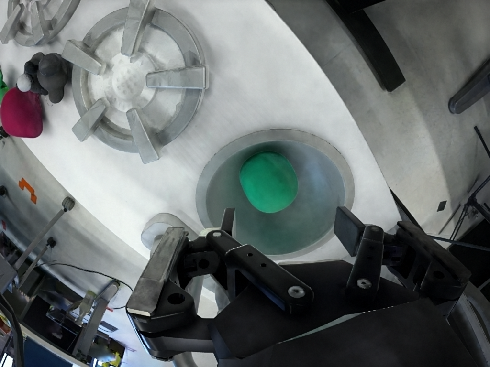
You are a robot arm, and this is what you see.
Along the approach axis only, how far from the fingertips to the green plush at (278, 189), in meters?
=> Approximately 0.05 meters.
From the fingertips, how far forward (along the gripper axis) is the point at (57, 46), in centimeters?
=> Roughly 2 centimeters.
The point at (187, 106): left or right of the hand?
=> Left, judging by the image.
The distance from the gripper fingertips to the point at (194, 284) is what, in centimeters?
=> Approximately 13 centimeters.
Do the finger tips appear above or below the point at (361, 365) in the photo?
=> The finger tips appear above the point at (361, 365) in the photo.
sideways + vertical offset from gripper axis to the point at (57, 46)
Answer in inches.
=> The alignment correction needed for the point at (57, 46) in gripper coordinates is 9 inches to the left and 6 inches up.
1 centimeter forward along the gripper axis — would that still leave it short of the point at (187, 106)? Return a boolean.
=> true
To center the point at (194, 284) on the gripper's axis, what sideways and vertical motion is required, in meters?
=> To center the point at (194, 284) on the tool axis, the gripper moves 0.09 meters to the left and 0.10 meters down.
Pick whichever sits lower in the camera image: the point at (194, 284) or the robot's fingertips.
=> The point at (194, 284) is lower in the camera image.
